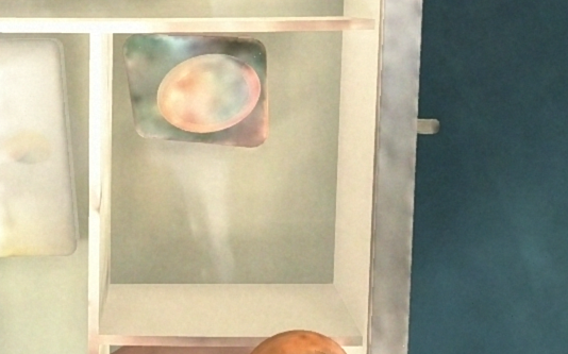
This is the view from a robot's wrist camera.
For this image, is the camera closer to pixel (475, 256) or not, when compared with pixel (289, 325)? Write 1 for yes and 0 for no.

0

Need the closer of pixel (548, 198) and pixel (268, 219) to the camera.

Pixel (268, 219).

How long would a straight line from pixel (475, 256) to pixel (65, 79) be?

263mm.

